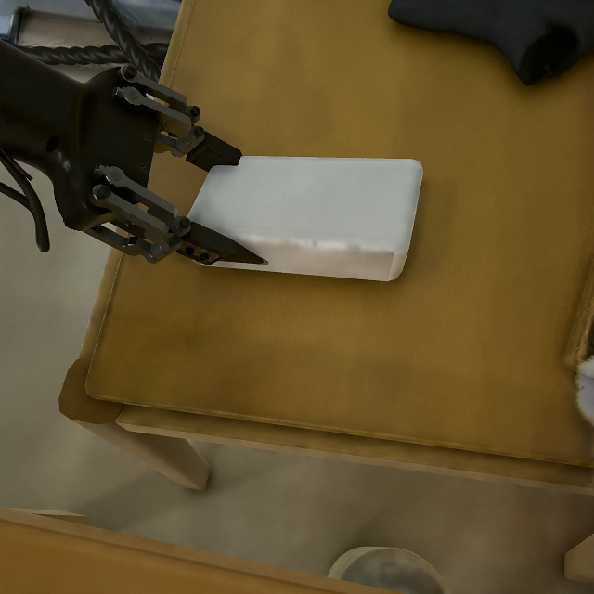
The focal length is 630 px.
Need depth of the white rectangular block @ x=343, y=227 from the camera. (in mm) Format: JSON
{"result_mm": 368}
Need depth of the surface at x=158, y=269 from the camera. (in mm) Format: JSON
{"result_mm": 423}
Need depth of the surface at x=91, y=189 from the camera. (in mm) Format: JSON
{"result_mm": 306}
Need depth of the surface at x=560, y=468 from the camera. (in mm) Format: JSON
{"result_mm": 380}
